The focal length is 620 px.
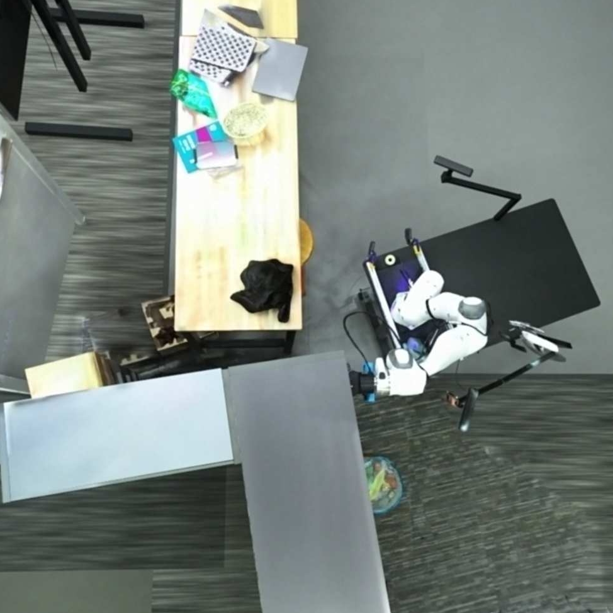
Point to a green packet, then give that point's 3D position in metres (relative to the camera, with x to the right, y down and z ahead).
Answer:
(186, 91), at (-0.592, -1.061, 3.079)

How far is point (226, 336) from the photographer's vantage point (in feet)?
12.575

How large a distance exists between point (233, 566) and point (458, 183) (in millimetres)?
2447

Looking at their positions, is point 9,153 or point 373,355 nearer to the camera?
point 9,153

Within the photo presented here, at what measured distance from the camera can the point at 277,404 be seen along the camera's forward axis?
196.0 cm

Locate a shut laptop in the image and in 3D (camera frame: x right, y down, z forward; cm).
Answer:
(278, 63), at (-14.2, -123.1, 315.5)

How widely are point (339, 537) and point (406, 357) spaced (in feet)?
2.070

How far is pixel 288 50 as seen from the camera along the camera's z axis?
3173mm

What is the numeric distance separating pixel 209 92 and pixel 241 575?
2651 mm

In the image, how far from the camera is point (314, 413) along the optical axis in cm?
196.2

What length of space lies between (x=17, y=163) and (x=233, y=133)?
1017 millimetres

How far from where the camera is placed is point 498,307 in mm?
3047

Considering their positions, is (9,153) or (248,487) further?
(9,153)

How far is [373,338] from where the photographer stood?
12.760ft

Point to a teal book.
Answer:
[185, 153]

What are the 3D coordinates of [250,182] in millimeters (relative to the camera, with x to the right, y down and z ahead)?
(-274, -605, 3031)

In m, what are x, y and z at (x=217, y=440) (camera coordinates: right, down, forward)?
(-0.280, 0.422, 1.953)

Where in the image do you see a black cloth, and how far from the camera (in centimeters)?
(270,287), 288.4 centimeters

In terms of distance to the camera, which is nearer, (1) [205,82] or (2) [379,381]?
(2) [379,381]

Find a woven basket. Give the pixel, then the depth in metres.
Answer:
(224,127), 3.034 metres

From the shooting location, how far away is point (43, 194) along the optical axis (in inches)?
127.31

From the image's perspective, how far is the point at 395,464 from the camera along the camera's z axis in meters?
3.740
